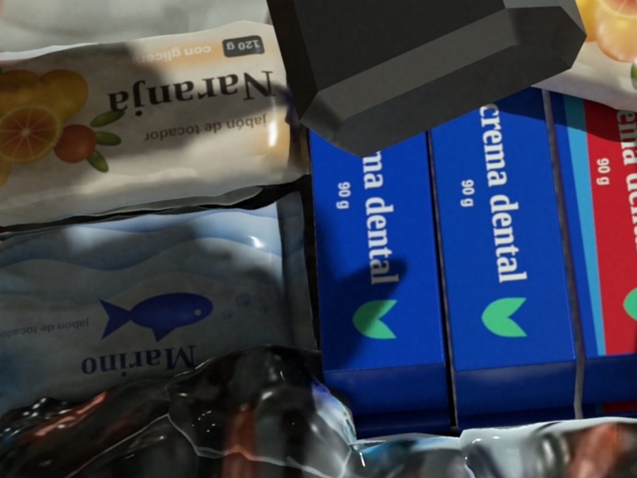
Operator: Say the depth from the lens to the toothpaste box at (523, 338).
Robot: Around 58.0 centimetres.
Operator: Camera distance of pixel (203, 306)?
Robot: I'd estimate 62.2 centimetres.
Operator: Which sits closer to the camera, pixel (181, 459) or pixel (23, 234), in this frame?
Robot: Pixel (181, 459) is closer to the camera.
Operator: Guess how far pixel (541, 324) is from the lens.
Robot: About 58.2 centimetres.
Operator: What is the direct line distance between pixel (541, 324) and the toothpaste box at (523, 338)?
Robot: I'd say 0.7 centimetres.
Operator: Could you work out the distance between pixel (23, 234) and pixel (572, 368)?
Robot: It comes to 19.3 centimetres.
